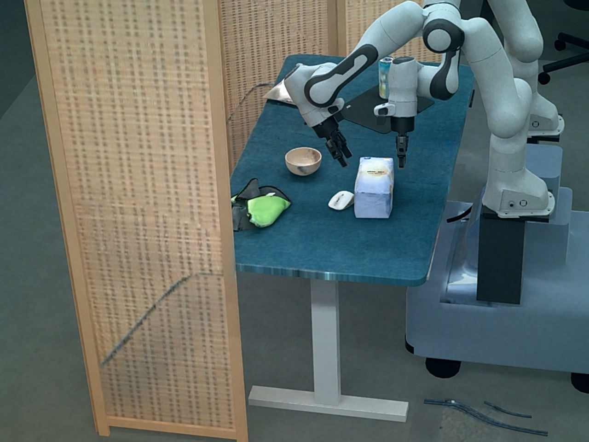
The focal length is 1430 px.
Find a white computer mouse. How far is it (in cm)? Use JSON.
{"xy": [339, 200], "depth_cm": 448.8}
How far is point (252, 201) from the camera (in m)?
4.488
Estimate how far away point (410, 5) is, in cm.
418.1
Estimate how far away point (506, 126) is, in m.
4.193
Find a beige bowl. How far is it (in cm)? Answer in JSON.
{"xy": [307, 157], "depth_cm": 471.8}
